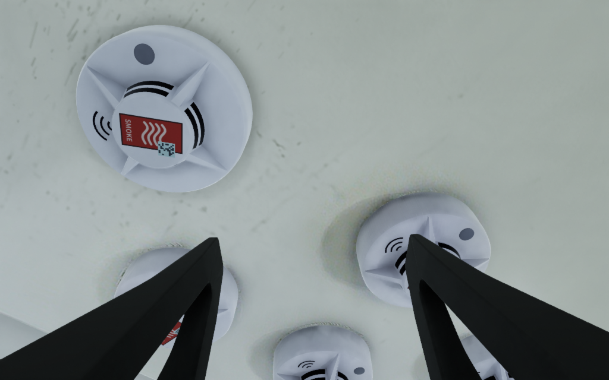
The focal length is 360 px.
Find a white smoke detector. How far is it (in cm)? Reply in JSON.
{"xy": [149, 122], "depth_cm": 18.5}
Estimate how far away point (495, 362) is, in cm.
32.5
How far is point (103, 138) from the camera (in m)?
0.205
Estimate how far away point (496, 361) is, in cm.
32.4
